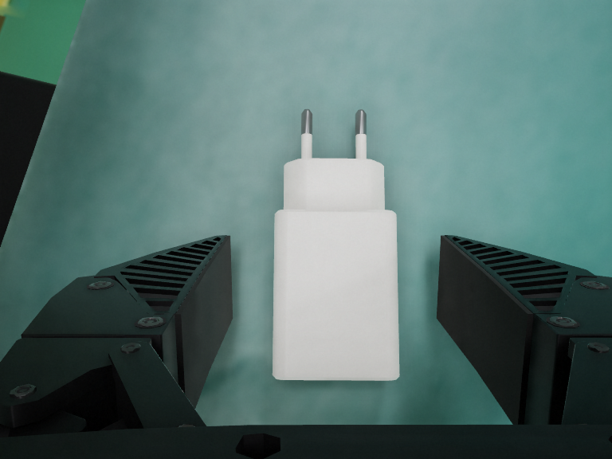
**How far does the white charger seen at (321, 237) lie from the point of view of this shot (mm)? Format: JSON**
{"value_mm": 162}

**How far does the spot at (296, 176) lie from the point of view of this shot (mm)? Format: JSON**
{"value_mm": 172}

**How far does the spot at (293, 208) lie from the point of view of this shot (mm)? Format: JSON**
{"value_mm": 171}

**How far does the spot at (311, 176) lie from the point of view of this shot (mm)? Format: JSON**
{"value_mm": 171}

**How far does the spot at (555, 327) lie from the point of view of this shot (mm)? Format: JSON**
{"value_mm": 92}

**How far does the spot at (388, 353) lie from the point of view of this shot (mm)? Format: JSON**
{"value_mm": 158}

